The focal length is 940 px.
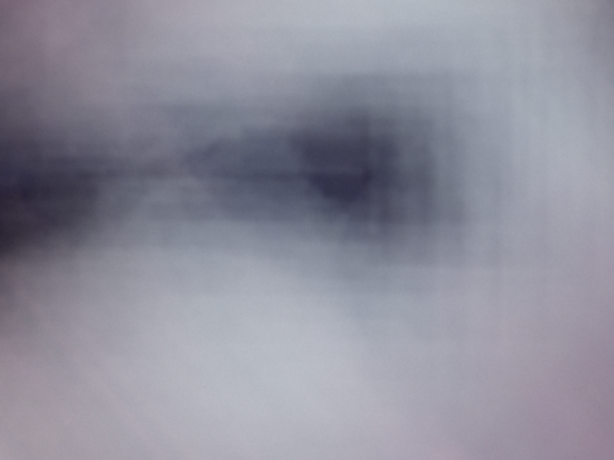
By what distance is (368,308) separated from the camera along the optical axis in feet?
0.611

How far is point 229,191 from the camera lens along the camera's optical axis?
0.186 meters

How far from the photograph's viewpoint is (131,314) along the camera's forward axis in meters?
0.188

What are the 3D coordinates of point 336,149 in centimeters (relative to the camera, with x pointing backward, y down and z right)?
(-18.4, -1.6, 0.6)

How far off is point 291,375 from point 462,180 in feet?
0.167

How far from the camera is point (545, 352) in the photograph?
0.186 meters

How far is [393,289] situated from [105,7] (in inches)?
3.15

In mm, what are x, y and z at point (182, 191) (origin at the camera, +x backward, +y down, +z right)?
(-186, -8, -25)

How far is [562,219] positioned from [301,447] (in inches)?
2.66

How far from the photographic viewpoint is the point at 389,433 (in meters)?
0.188

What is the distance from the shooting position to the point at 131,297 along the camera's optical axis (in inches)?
7.38

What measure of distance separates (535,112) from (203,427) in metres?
0.090

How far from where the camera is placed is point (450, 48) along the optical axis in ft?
0.599

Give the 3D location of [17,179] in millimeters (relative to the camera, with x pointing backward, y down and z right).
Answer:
(-186, -10, -58)

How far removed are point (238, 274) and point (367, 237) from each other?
27mm

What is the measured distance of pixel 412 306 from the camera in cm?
18.6

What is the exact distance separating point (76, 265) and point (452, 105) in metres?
0.081

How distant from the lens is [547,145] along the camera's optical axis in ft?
0.602
